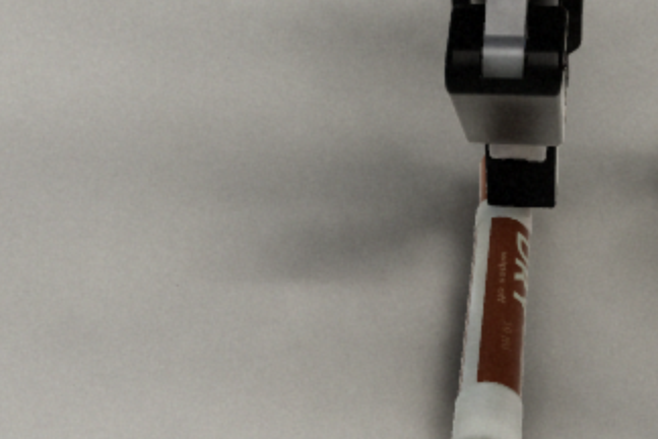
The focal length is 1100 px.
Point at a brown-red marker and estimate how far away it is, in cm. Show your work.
Position in the image: (496, 281)
Endpoints: (465, 337), (523, 343)
Size in pixels = sqrt((523 - 465)^2 + (343 - 337)^2) = 58 px
Physical size ≈ 1.6 cm
Distance from the camera = focal length * physical size / size in pixels = 1100 * 1.6 / 58 = 30.3 cm
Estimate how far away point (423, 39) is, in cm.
45.2
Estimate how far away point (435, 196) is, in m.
0.377
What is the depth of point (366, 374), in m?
0.319
